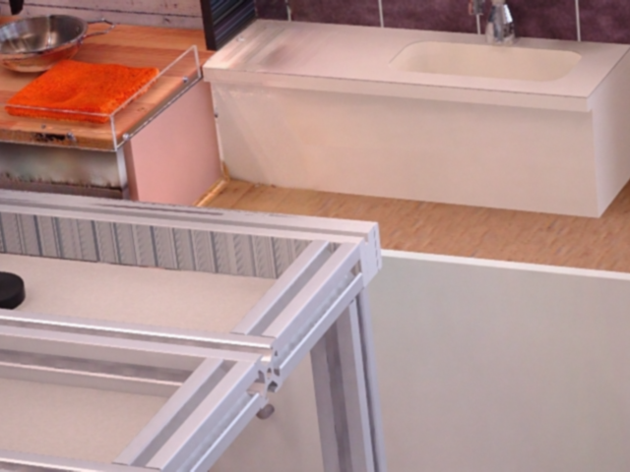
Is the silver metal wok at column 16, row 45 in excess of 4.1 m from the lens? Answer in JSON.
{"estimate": false}
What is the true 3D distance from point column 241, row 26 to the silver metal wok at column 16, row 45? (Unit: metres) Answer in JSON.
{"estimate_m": 0.2}
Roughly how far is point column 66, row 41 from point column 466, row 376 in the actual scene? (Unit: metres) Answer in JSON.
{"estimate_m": 0.5}
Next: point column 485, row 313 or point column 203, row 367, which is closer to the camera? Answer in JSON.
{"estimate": "point column 203, row 367"}
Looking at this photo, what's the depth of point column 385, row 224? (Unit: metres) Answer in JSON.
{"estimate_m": 2.5}
